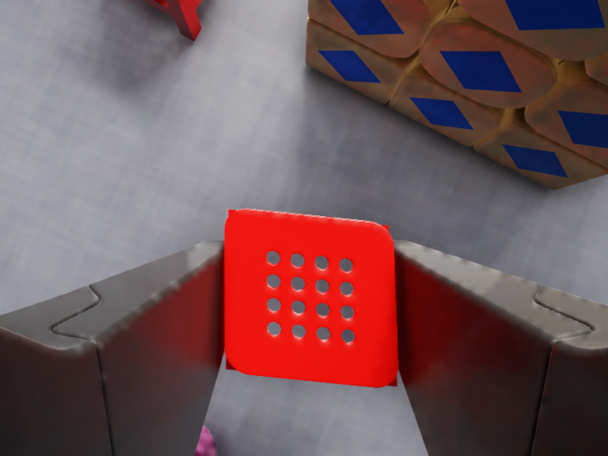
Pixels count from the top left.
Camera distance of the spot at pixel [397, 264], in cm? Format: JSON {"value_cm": 7.9}
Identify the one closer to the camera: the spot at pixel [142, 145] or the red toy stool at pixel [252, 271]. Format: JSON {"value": "red toy stool at pixel [252, 271]"}
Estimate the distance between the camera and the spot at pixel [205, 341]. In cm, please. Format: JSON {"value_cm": 7.1}
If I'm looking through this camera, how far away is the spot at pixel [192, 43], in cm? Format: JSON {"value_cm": 15.3}
